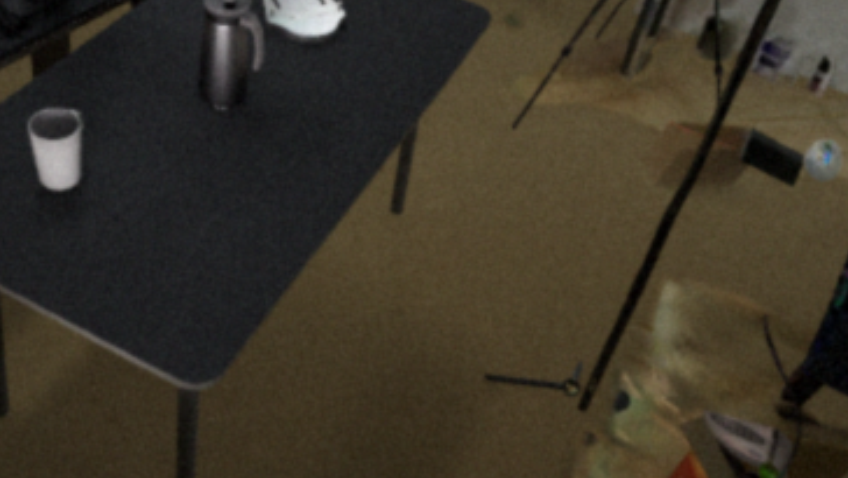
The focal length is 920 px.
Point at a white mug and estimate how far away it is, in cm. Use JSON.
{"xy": [57, 152], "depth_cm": 155.8}
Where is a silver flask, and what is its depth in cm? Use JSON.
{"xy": [231, 87], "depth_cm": 182.7}
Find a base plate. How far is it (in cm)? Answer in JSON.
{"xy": [322, 17], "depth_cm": 211.5}
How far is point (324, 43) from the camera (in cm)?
208.0
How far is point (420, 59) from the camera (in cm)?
209.8
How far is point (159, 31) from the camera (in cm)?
200.7
